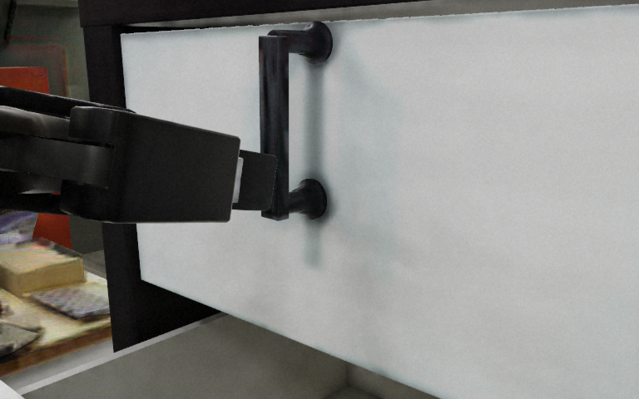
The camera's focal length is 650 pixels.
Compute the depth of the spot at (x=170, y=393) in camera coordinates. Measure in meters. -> roughly 0.45 m
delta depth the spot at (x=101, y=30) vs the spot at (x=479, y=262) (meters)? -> roughly 0.15 m
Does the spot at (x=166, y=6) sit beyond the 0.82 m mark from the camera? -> no
